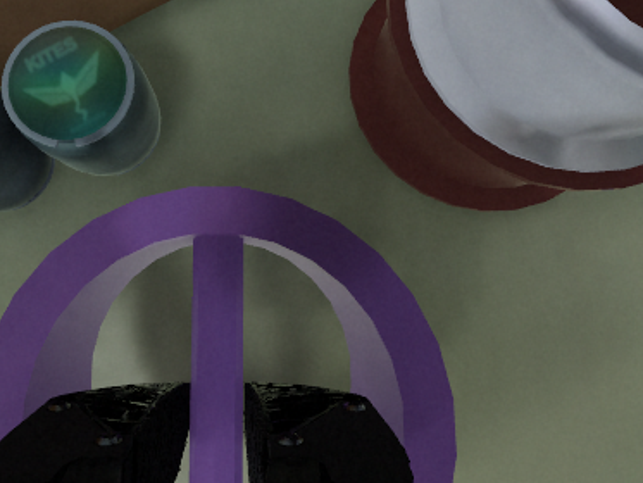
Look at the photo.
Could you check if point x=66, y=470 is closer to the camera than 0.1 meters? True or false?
true

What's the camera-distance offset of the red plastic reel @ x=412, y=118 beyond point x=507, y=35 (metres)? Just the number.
0.071

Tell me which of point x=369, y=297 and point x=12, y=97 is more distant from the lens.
point x=12, y=97

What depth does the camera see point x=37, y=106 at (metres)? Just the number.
0.170

